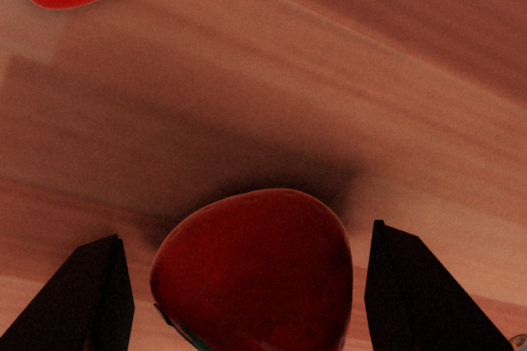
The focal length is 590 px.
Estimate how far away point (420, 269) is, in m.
0.114
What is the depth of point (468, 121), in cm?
13.3
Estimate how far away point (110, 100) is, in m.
0.114
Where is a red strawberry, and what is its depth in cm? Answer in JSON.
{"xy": [262, 294], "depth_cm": 10.8}
